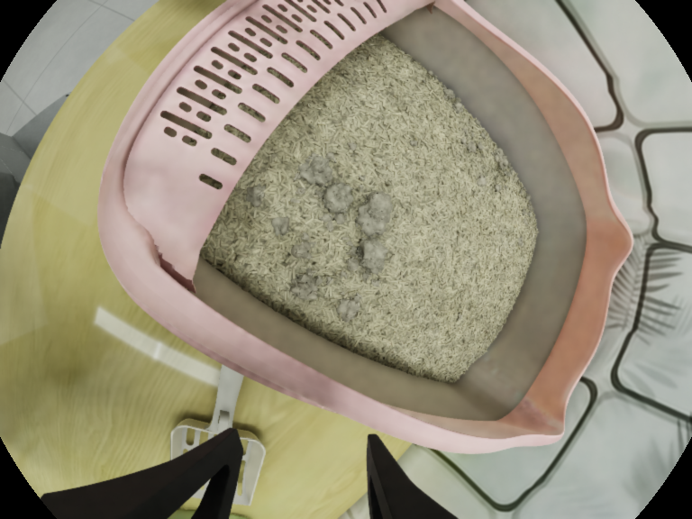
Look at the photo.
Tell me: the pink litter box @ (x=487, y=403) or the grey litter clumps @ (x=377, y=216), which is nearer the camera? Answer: Pretty sure it's the grey litter clumps.
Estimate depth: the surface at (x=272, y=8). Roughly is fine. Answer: I'd say 10 centimetres.
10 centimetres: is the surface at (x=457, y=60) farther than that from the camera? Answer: yes
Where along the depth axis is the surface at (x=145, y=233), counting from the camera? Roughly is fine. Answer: Close to 9 centimetres.
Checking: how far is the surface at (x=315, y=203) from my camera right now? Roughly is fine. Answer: The surface at (x=315, y=203) sits about 21 centimetres away.
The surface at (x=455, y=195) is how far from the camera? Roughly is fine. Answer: Approximately 26 centimetres.
